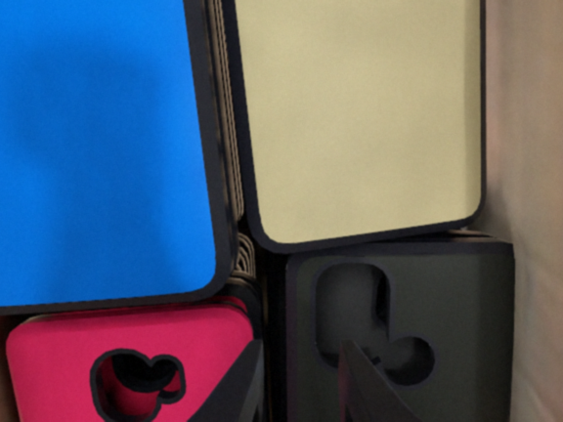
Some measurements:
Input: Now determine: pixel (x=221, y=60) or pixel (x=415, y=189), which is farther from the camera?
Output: pixel (x=221, y=60)
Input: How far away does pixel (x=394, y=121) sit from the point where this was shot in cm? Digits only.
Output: 11.2
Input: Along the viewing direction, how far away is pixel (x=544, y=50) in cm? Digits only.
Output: 9.7
